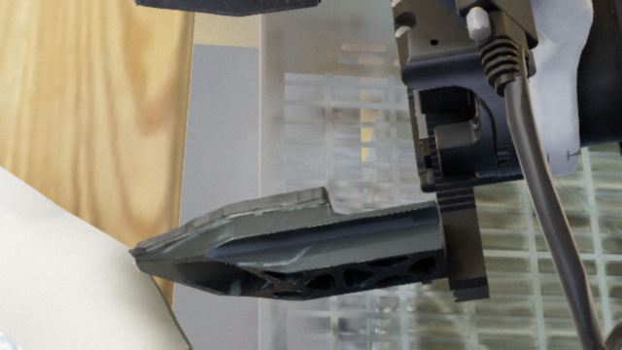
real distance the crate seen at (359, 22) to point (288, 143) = 8.7 cm
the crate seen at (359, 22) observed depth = 89.6 cm
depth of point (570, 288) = 29.3 cm
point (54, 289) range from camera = 40.1 cm
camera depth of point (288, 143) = 90.6 cm
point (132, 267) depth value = 41.2 cm
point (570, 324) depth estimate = 86.3 cm
